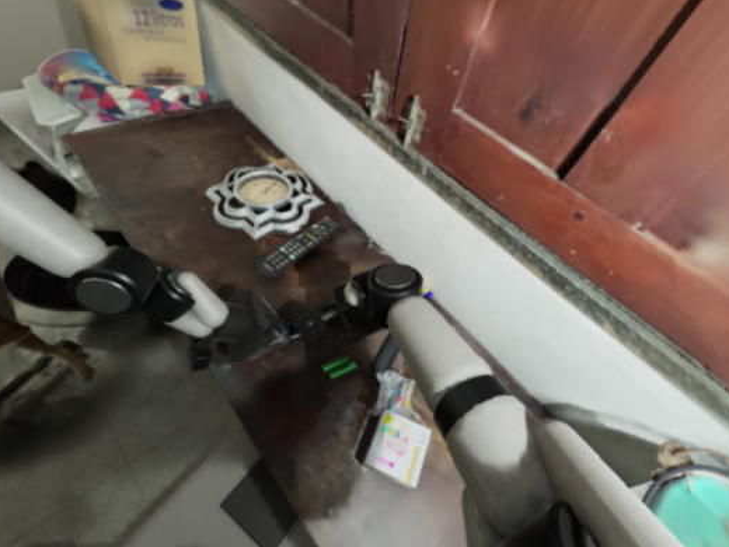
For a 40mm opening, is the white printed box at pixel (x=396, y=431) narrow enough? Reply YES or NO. NO
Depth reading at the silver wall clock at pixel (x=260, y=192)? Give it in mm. 727
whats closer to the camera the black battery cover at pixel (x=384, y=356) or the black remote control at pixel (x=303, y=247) black battery cover
